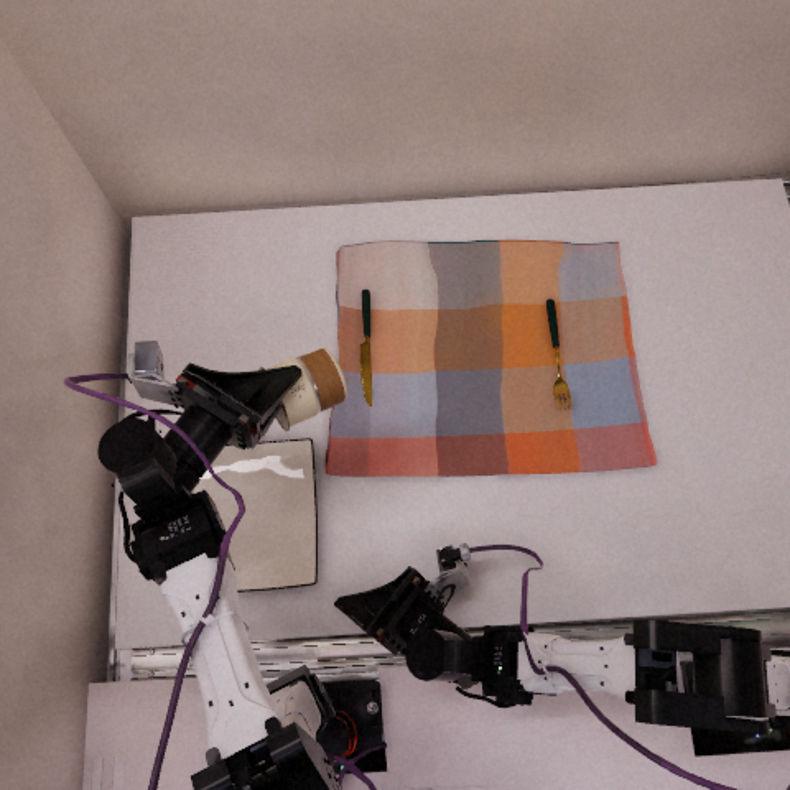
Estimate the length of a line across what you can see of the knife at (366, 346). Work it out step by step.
Physical span ≈ 18.6 cm
Edge pixels: (366, 289), (366, 401)
Span in pixels = 401 - 289 = 112 px
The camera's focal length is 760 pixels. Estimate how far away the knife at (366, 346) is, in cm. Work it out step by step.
Distance from the camera = focal length * physical span / span in pixels = 760 * 18.6 / 112 = 126.2 cm
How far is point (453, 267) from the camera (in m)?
1.244
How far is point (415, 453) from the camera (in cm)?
114.4
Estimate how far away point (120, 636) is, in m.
1.070
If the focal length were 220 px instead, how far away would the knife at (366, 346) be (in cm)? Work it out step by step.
Distance from the camera = focal length * physical span / span in pixels = 220 * 18.6 / 112 = 36.5 cm
